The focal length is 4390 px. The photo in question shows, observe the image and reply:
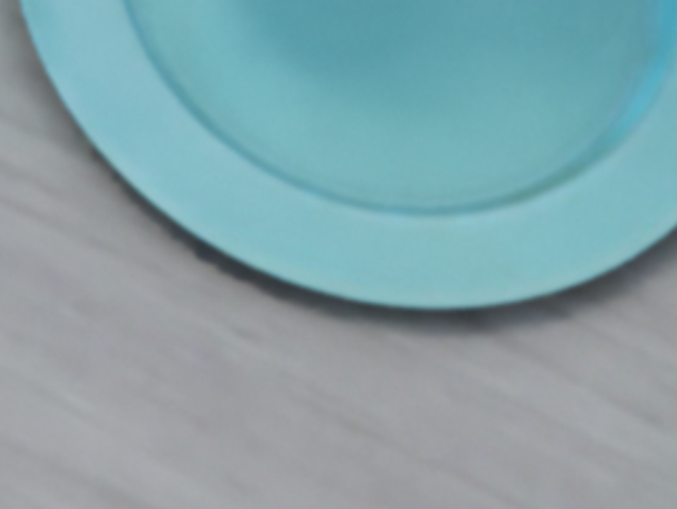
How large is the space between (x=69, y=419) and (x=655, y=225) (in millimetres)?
188

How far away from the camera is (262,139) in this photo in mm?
1322

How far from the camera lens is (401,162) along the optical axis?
1327mm

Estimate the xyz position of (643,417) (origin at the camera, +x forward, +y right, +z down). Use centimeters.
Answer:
(130.8, 9.1, 4.8)

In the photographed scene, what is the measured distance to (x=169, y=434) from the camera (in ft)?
4.20

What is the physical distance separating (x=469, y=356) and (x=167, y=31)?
137 millimetres

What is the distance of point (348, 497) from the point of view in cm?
128.0

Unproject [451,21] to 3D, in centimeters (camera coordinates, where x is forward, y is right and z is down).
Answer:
(135.2, 3.5, -7.2)

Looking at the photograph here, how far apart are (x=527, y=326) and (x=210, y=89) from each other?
120mm

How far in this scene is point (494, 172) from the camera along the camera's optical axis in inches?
52.38

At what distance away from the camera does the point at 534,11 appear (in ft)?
4.46

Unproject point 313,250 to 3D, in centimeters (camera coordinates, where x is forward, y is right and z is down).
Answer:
(129.8, -0.7, -0.1)

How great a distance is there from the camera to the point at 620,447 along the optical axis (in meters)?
1.30

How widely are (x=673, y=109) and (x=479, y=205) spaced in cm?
6.9

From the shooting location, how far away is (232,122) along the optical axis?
132.3 cm

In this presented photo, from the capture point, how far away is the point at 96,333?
4.232 ft

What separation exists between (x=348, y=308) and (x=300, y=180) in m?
0.04

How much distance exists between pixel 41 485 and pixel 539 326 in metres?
0.16
